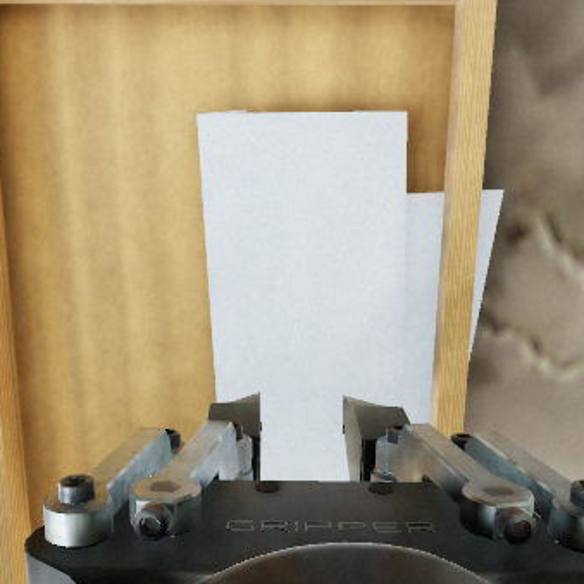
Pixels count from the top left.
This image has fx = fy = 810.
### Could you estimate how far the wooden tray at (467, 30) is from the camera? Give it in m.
approximately 0.23 m

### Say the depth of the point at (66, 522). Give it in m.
approximately 0.11 m

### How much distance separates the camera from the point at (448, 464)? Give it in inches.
approximately 5 in

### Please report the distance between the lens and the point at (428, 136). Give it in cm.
approximately 25 cm

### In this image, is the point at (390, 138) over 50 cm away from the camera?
no

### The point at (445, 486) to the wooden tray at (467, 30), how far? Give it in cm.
approximately 14 cm

